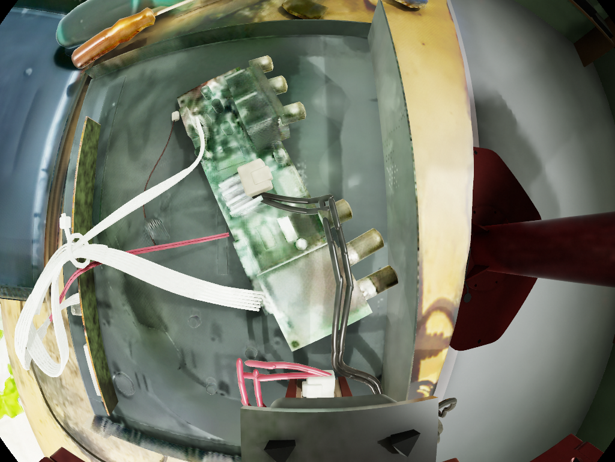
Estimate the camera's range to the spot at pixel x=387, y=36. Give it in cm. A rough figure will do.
The depth is 10 cm.
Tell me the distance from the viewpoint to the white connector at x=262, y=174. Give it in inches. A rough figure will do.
4 in, roughly.
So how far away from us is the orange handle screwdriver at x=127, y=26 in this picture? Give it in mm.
Approximately 106 mm.
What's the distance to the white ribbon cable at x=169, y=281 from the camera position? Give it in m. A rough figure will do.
Roughly 0.07 m from the viewpoint.
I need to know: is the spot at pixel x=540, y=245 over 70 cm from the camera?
no
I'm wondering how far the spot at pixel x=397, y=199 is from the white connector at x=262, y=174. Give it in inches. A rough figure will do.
Straight line: 2 in.
